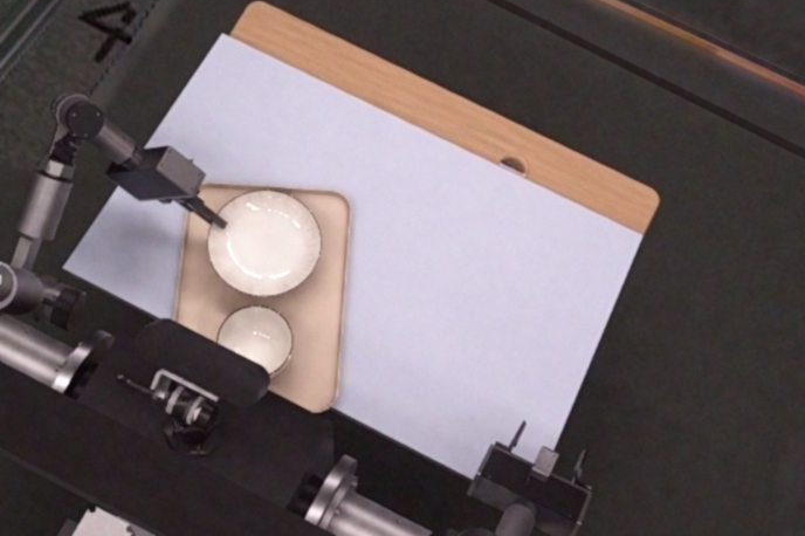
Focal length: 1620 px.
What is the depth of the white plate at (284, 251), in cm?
255.8
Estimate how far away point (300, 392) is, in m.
2.525
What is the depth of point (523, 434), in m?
2.523
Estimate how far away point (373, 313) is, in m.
2.588
